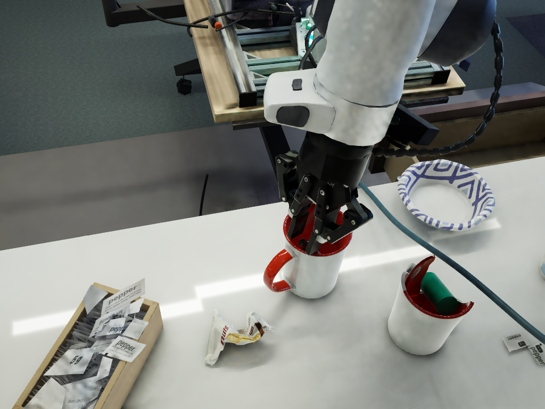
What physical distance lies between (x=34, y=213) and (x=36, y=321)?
1341 millimetres

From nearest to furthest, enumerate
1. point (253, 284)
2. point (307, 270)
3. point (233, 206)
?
point (307, 270)
point (253, 284)
point (233, 206)

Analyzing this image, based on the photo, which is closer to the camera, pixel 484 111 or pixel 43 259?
pixel 43 259

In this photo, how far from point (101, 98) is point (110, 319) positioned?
6.235ft

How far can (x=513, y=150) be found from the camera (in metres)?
1.27

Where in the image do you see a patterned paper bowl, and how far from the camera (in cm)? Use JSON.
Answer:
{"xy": [423, 191], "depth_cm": 92.3}

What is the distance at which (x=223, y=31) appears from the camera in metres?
1.37

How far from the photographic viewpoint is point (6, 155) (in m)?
2.14

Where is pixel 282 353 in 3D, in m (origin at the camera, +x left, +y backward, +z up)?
(-0.013, -0.722, -0.193)

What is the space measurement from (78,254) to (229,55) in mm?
675

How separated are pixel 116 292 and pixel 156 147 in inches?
61.77

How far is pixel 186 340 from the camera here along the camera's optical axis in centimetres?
72.7

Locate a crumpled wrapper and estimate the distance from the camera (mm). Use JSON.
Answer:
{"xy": [226, 333], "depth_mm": 695}

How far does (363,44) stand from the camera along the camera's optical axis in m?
0.48

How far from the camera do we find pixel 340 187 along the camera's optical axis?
59.7 cm

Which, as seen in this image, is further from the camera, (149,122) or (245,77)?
(149,122)

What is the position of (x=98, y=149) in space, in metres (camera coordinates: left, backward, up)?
(0.686, -2.187, 0.217)

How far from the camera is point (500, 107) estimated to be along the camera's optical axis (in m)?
1.18

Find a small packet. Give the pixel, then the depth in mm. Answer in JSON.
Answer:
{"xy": [539, 356], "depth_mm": 735}

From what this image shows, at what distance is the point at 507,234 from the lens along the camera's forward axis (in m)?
0.87
